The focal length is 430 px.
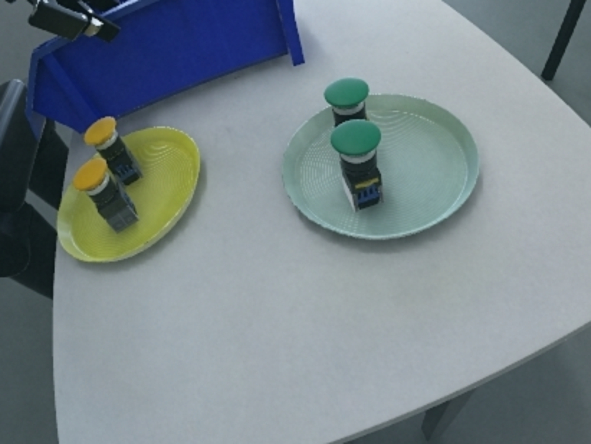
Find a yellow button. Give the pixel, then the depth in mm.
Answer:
[117, 210], 411 mm

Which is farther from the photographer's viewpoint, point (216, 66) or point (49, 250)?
point (49, 250)

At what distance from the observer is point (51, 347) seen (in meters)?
1.250

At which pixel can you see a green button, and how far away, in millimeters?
(361,180), 346 millimeters

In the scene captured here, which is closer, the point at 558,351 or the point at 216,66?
the point at 216,66

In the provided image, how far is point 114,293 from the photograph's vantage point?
389mm

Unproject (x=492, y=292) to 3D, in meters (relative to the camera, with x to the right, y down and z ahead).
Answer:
(0.154, 0.055, 0.306)

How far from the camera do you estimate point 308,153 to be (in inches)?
17.09

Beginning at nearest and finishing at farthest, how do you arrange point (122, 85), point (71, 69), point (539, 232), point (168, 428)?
point (168, 428), point (539, 232), point (71, 69), point (122, 85)

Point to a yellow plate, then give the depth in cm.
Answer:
(174,168), 46.7 cm

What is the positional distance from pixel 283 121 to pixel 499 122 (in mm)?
240

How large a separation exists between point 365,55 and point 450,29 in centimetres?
13.7

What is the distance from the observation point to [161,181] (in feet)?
1.509

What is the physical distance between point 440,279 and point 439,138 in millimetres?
160

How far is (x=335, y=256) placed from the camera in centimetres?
35.9

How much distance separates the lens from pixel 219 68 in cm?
53.5

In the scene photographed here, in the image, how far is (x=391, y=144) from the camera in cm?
41.7

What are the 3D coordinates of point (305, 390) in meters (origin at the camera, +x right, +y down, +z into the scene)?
(0.006, 0.124, 0.297)

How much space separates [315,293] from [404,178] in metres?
0.139

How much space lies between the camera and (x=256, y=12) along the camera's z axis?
482 mm
